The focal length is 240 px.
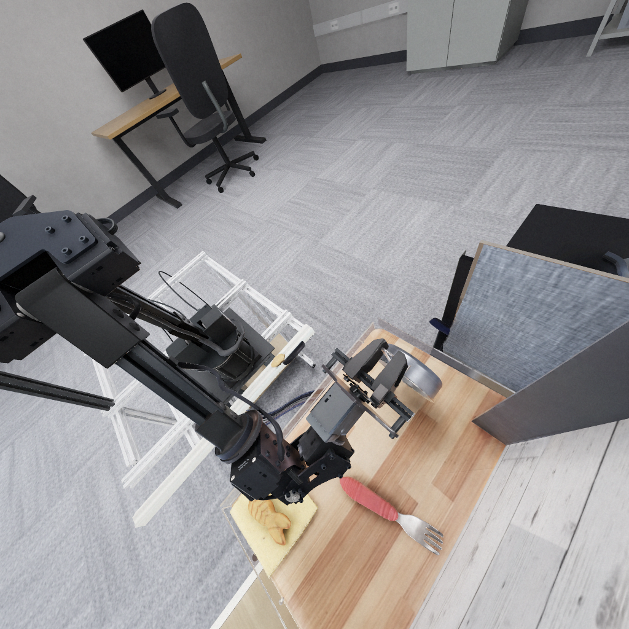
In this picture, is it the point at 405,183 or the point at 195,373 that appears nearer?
the point at 195,373

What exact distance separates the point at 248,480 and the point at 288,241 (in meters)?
1.65

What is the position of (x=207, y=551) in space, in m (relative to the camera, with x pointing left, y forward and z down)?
(0.385, 0.856, 0.856)

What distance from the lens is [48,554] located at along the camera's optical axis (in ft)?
3.32

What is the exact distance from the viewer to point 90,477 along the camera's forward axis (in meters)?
1.15

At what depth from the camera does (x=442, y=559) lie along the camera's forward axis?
28.4 centimetres

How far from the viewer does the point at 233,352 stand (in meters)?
0.41

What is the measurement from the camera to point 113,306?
0.589 feet

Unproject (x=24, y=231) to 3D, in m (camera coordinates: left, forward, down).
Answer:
(0.195, 0.159, -0.056)

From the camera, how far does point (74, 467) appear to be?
120.3 centimetres

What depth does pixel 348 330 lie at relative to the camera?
1.17 metres

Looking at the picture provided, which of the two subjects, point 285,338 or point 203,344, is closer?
point 203,344

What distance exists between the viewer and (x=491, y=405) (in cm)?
35.1

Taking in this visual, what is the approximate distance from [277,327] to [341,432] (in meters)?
0.34

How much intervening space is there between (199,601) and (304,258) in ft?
5.09

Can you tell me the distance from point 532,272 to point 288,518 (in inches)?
16.52

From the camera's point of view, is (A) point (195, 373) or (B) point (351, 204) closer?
(A) point (195, 373)
